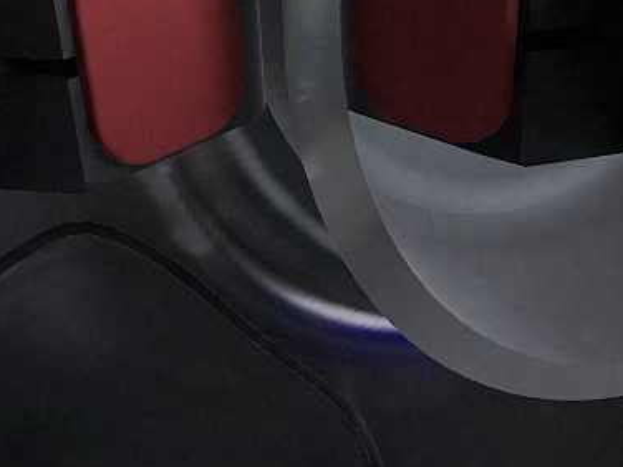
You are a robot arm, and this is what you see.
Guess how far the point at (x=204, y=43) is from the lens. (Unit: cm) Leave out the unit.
12.7
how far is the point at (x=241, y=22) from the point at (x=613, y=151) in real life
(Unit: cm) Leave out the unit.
6.1
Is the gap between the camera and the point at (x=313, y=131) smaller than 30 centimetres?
yes
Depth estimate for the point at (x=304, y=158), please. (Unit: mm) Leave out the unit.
132
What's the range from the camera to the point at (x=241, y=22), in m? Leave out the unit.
0.135
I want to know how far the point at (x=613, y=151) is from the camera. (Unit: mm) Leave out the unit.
125
